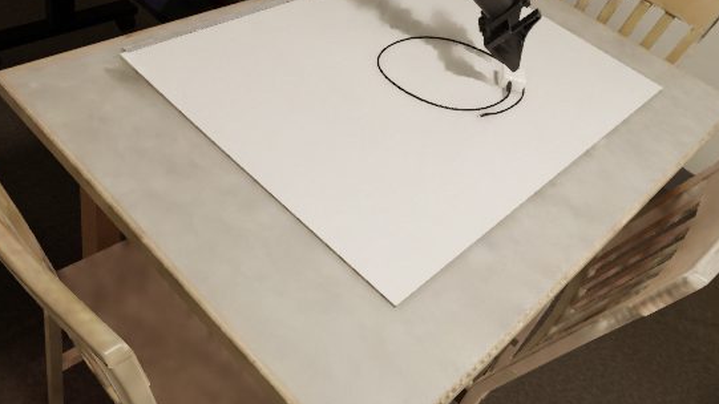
measured depth of the wooden chair seen at (121, 306):
106.8 cm.
d_depth(the spot at pixel (479, 92), the spot at pixel (564, 254)):
23.4 cm.
larger camera distance the spot at pixel (623, 43) or the spot at pixel (206, 402):
The spot at pixel (623, 43).
viewer distance to the whiteboard seen at (263, 72):
108.5 cm.
